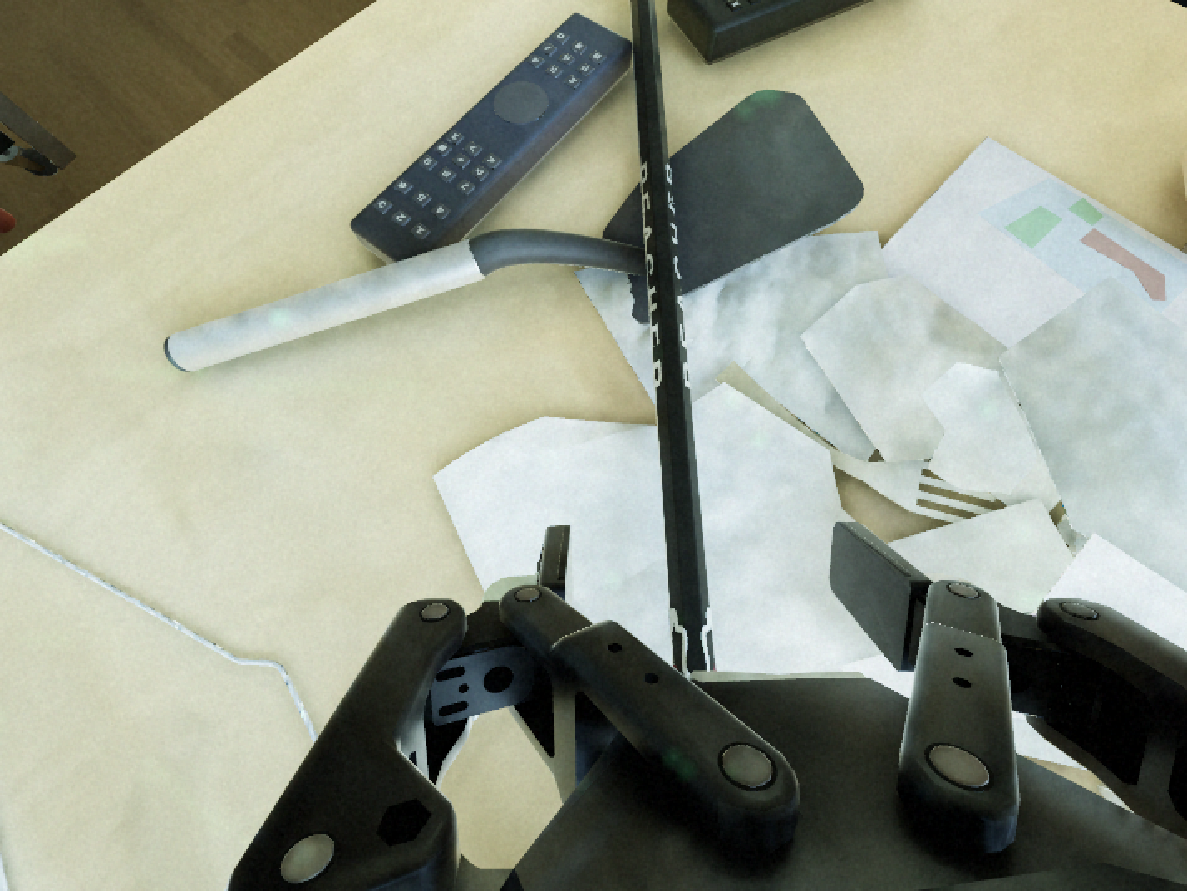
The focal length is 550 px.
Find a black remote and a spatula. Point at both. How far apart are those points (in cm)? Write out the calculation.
Black remote: at (429, 221), depth ≈ 28.2 cm
Spatula: at (757, 155), depth ≈ 27.9 cm
Difference in the image plane ≈ 17.1 cm
Depth difference = 28.2 - 27.9 = 0.3 cm
Total distance = √(difference in the image plane² + depth difference²) = √(17.1² + 0.3²) = 17.1 cm
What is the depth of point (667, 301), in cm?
24.4
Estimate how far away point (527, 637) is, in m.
0.101
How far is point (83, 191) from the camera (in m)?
1.273
